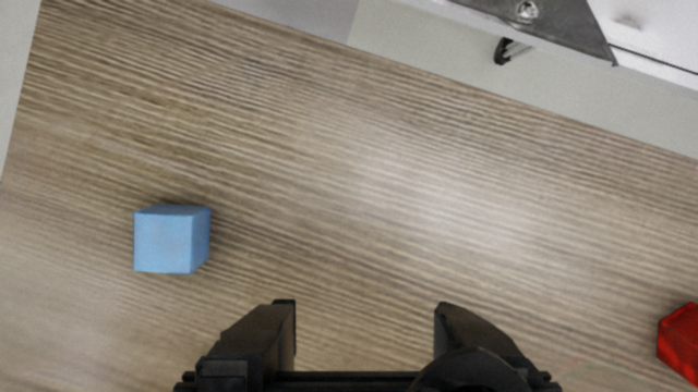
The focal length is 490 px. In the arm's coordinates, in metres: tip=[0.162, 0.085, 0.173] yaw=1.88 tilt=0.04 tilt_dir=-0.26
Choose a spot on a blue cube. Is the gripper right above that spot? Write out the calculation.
Blue cube: at (175, 246)
Spot straight below the gripper: (361, 263)
Error right in the image ~ -0.093 m
Error up in the image ~ 0.016 m
Image right, in the arm's axes = (cos(yaw), sin(yaw)) = (cos(1.88), sin(1.88)) = (-0.304, 0.953)
Image up, in the arm's axes = (-sin(yaw), cos(yaw)) = (-0.953, -0.304)
Move = error right * image right + error up * image up = -0.093 * (-0.304, 0.953) + 0.016 * (-0.953, -0.304) = (0.013, -0.093) m
Goal = tip + move = (0.162, 0.085) + (0.013, -0.093) = (0.175, -0.008) m
Length of the move = sqrt(0.013**2 + (-0.093)**2) = 0.094 m
Lined up (within 0.02 m)? 0.094 >= 0.02, so no
